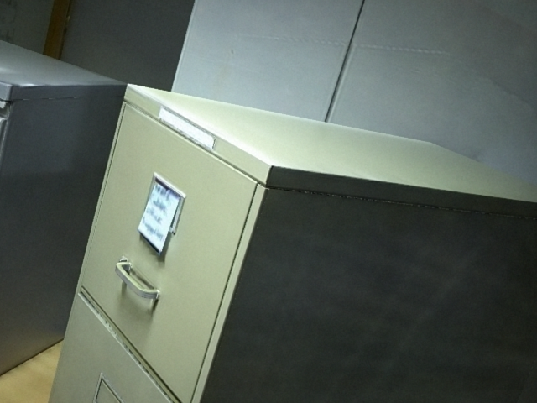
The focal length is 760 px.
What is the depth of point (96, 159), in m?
1.77
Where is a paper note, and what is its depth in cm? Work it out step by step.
Pixel: (163, 199)
Endpoints: (148, 243), (167, 189)
Size in pixels = √((167 − 148)² + (243 − 189)²) = 57 px
Actual size ≈ 7.8 cm
Depth = focal length × actual size ÷ size in pixels = 760 × 7.8 ÷ 57 = 104.0 cm
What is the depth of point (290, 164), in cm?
88.4
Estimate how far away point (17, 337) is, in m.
1.73
